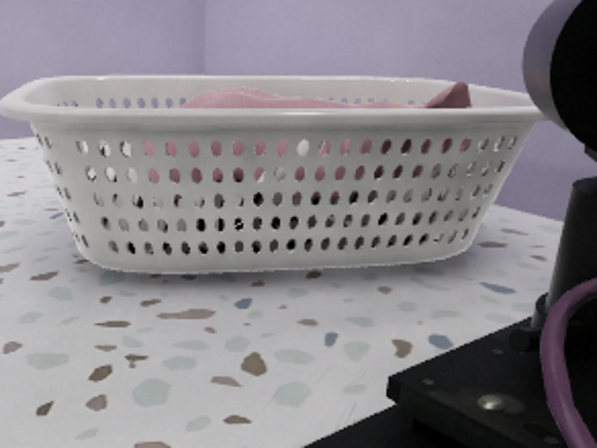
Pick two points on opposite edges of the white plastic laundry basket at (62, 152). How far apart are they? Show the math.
Physical size ≈ 29.2 cm
Edge pixels: (49, 174), (508, 174)
Size in the image = 508 − 49 = 459 px
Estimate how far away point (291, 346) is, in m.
0.299
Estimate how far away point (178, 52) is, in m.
0.951
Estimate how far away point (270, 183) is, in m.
0.346
